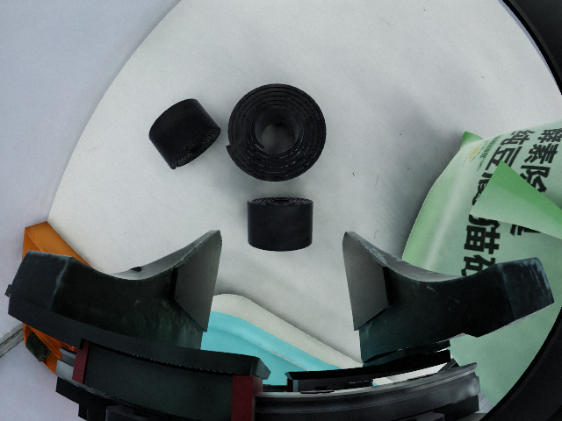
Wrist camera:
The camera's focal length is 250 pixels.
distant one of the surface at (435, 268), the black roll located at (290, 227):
the black roll located at (290, 227)
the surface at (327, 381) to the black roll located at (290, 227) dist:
0.160 meters
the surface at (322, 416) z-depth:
0.028 meters
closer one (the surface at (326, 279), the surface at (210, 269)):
the surface at (210, 269)
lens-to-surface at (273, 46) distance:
0.248 meters
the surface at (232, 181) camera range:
0.276 meters
